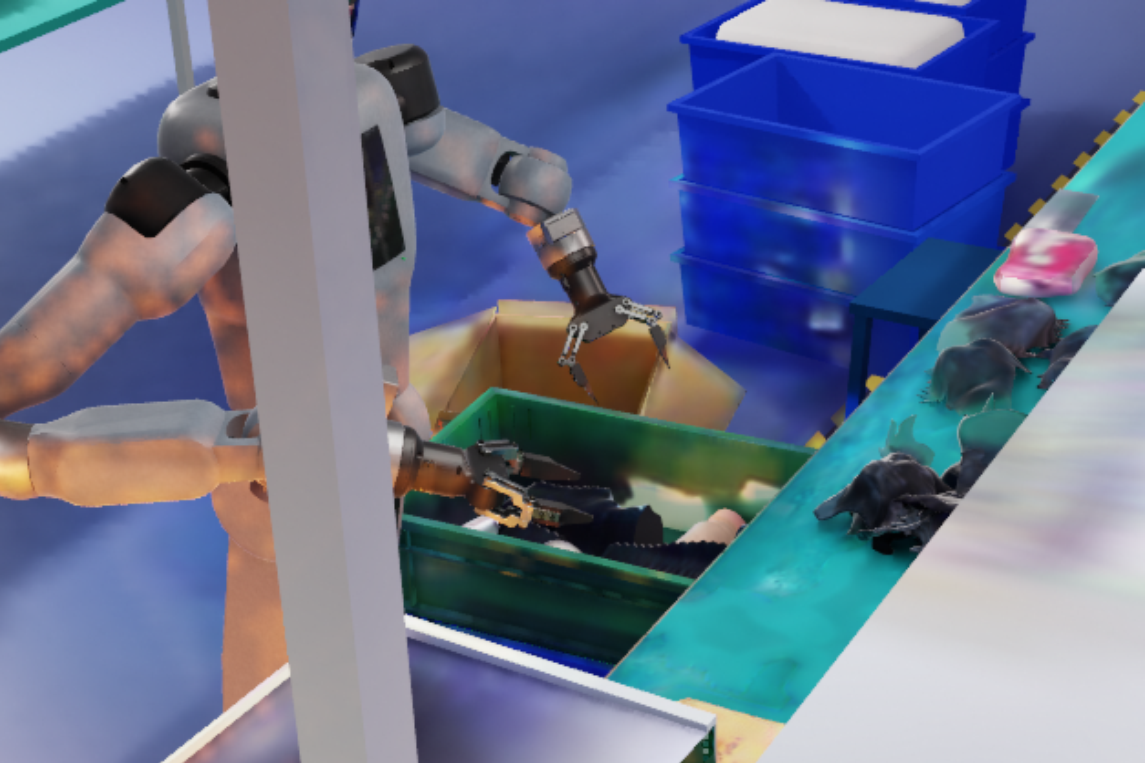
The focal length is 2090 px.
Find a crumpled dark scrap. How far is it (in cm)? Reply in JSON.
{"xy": [873, 504], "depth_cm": 233.5}
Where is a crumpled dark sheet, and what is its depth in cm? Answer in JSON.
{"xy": [857, 524], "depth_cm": 237.3}
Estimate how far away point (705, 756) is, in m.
1.432
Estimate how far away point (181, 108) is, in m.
2.202
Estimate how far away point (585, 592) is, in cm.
286.2
